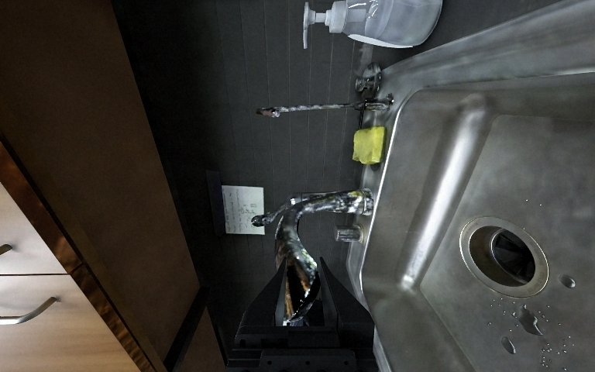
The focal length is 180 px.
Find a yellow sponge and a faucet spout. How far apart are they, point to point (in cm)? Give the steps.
Yellow sponge: pixel (366, 143), depth ~ 37.0 cm
Faucet spout: pixel (301, 266), depth ~ 18.4 cm
Offset across the image ~ 21.7 cm
Depth offset = 37.0 - 18.4 = 18.6 cm
Straight-line distance = sqrt(offset across the image**2 + depth offset**2) = sqrt(21.7**2 + 18.6**2) = 28.6 cm
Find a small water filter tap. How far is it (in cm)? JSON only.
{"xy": [372, 105], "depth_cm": 33.2}
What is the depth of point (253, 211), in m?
0.566
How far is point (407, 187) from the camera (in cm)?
37.0
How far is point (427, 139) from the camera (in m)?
0.328
